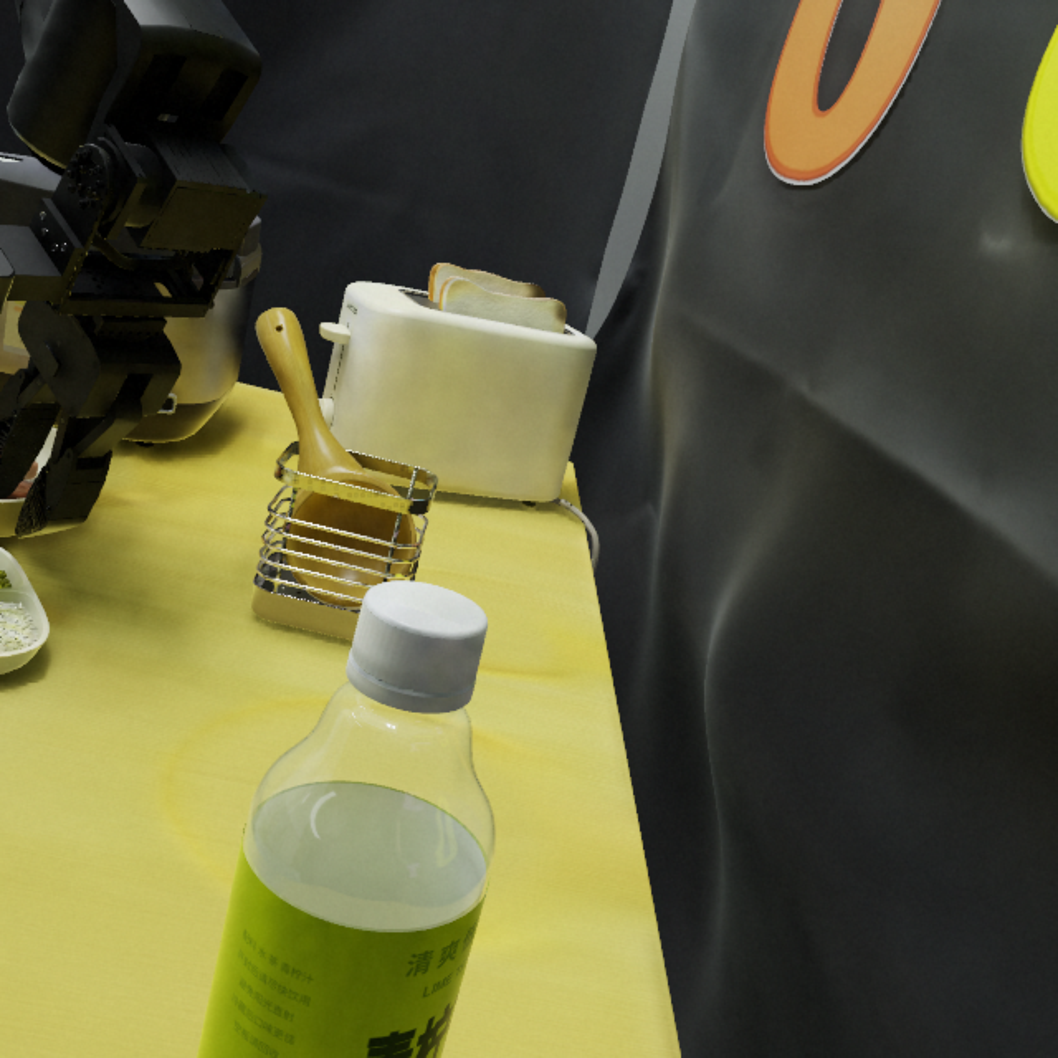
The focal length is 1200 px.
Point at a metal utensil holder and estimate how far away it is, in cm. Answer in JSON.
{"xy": [271, 597], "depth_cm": 75.6}
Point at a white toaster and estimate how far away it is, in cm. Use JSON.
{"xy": [395, 344], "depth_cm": 102.8}
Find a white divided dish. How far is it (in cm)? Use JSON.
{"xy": [28, 600], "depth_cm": 67.7}
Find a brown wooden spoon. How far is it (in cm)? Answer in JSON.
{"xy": [283, 338], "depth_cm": 78.7}
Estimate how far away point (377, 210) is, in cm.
169.5
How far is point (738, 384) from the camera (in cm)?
109.5
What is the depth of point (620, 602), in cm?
147.8
